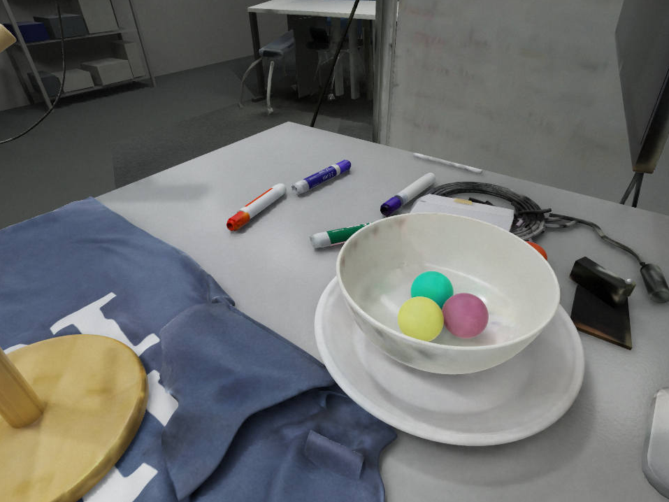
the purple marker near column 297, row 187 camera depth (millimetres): 593
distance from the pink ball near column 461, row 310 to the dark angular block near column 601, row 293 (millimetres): 175
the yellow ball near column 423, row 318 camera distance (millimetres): 327
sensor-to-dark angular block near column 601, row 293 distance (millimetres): 397
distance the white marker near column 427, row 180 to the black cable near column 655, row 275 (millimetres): 301
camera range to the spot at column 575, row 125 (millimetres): 1033
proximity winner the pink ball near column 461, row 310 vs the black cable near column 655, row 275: pink ball
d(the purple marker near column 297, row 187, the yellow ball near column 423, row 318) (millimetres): 331
